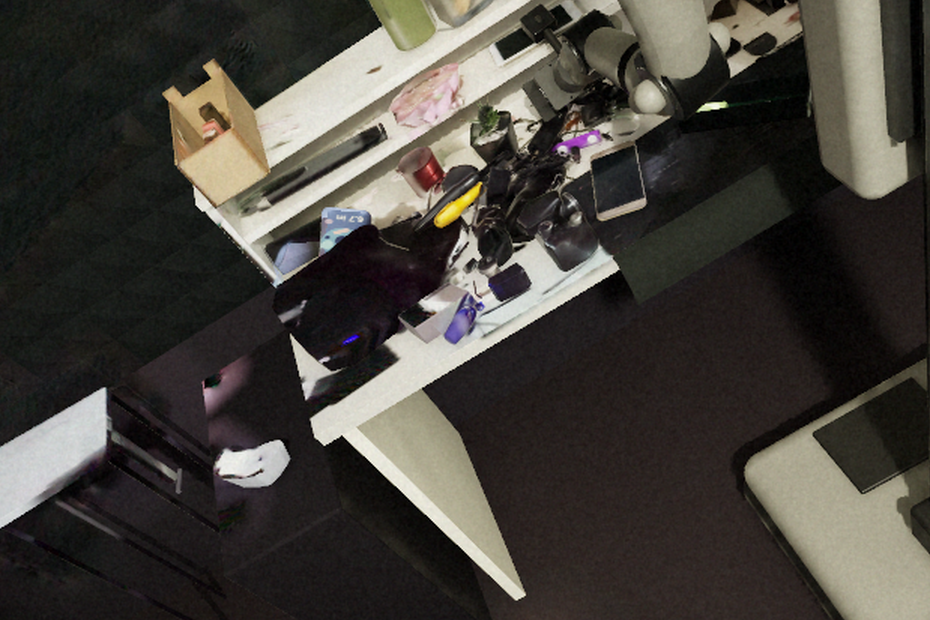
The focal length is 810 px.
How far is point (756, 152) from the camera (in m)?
1.103
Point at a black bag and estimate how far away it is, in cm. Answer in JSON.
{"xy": [380, 276], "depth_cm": 120.2}
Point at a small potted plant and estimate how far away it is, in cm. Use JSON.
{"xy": [484, 141], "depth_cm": 128.8}
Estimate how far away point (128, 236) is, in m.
1.458
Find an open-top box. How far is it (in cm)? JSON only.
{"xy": [226, 164], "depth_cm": 115.6}
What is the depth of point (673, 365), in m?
1.903
